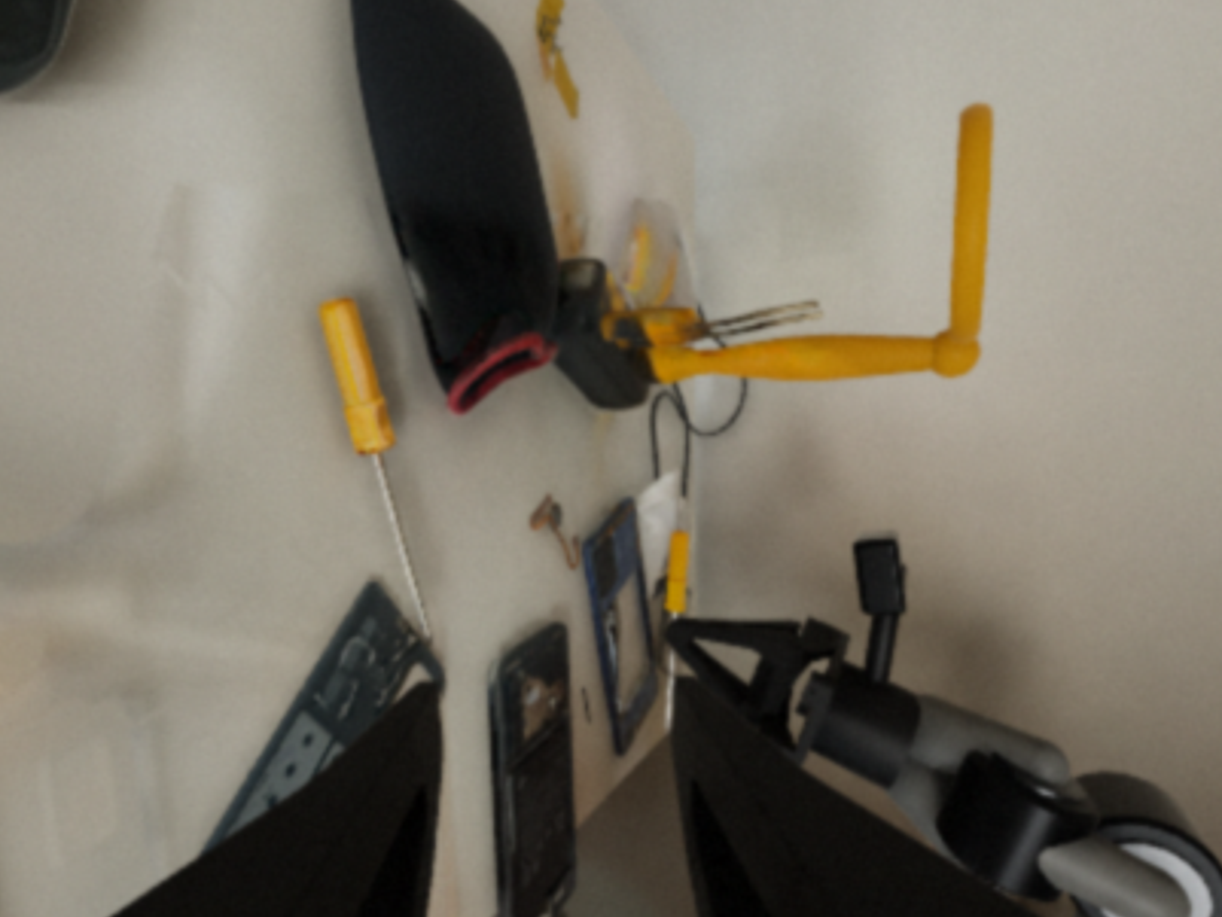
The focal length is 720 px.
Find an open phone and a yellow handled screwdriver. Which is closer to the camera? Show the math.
Open phone: pixel (537, 851), depth ≈ 36.8 cm
Yellow handled screwdriver: pixel (358, 379), depth ≈ 24.4 cm
Compare the depths: 24.4 < 36.8
Answer: yellow handled screwdriver
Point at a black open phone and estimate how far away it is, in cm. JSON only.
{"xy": [522, 708], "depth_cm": 34.9}
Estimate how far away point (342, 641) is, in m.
0.253
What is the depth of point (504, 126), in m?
0.305
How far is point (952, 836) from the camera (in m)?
0.361
